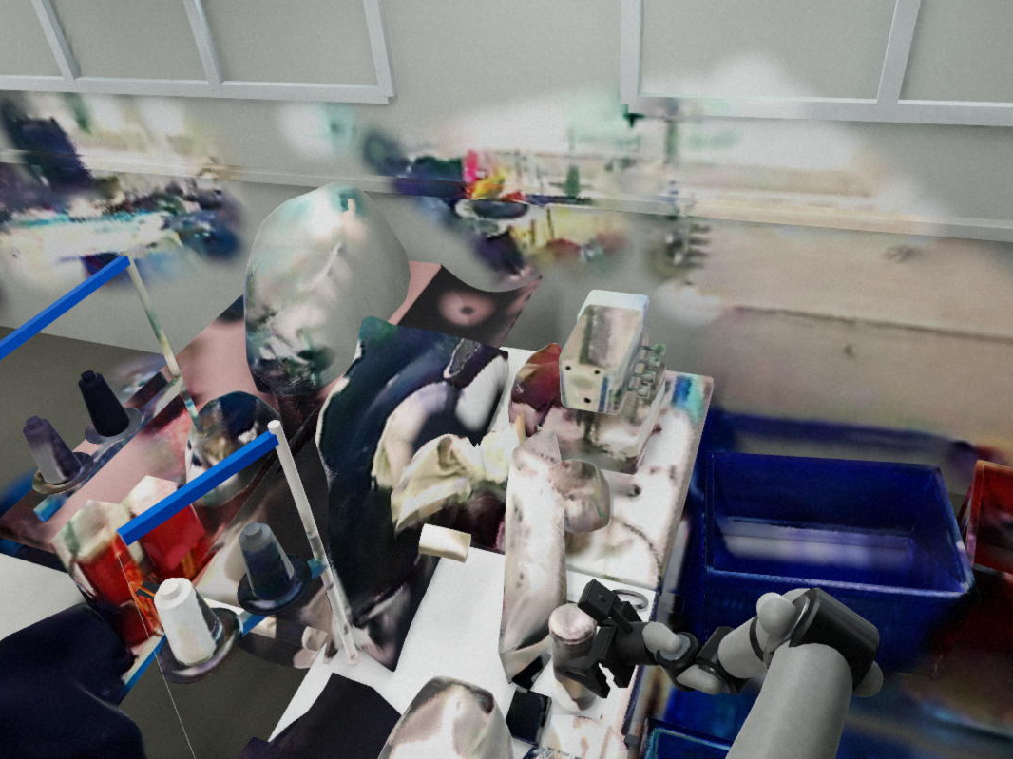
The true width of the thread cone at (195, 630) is 6.1 centimetres.
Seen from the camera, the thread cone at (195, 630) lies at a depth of 101.3 centimetres.
